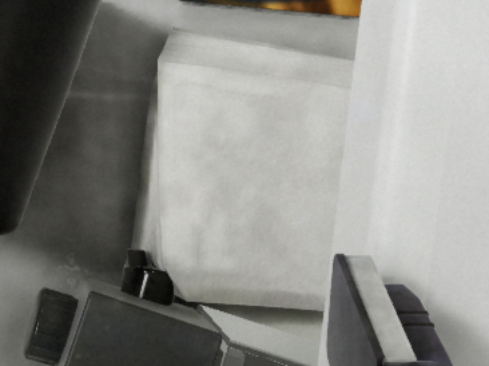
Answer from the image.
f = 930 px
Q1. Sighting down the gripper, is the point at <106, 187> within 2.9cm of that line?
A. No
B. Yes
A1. A.

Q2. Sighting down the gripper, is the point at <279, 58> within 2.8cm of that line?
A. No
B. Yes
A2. A.

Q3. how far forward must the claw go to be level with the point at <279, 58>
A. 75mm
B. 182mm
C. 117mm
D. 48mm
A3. B.

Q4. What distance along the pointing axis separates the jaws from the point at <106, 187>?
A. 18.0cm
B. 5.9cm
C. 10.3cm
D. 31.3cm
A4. A.

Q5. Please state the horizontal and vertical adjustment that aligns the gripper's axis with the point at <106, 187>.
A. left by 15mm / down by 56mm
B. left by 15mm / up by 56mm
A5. A.

